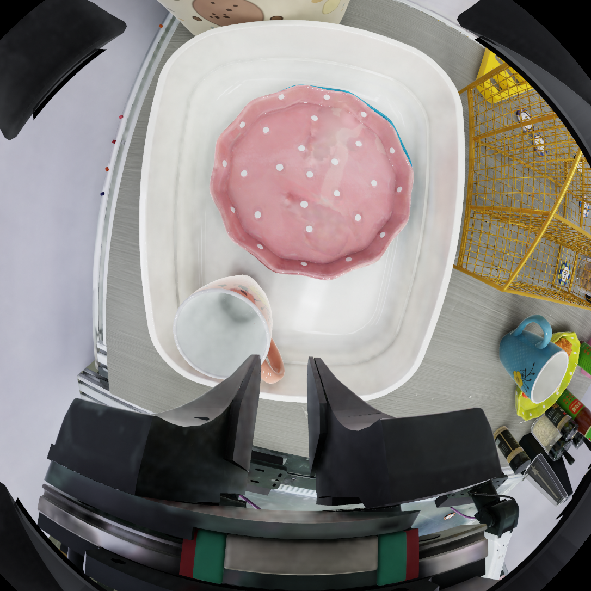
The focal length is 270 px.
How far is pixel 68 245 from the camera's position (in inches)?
10.96

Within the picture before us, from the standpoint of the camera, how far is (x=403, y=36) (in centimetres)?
20.5

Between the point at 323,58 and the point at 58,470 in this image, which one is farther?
the point at 323,58

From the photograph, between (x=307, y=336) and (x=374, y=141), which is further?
(x=307, y=336)

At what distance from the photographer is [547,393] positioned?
0.243 meters

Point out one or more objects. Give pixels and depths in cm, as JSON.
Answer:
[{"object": "gold wire rack", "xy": [460, 263], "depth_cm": 25.0}, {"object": "pink plate", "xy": [297, 201], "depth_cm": 24.7}, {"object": "small dark spice jar", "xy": [553, 413], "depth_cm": 34.0}, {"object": "blue mug", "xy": [518, 346], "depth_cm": 27.8}, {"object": "orange-pink mug", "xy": [219, 329], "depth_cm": 27.4}, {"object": "small black-capped jar", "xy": [501, 435], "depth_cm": 36.8}]

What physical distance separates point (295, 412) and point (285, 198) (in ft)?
0.941

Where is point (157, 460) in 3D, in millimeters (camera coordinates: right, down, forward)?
(-21, 26, 32)

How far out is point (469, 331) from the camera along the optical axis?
32.1cm

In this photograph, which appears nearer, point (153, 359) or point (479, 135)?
point (479, 135)

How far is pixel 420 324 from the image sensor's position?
243 mm

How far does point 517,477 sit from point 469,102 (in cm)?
94.6

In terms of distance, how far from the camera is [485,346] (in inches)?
12.96

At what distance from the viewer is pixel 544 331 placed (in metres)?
0.228

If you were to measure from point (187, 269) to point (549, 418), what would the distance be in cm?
74.7

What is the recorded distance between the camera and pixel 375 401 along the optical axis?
0.354 metres

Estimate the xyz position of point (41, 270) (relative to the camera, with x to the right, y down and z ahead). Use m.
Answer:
(-0.332, -0.038, 0.235)

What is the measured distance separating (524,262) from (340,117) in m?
0.217
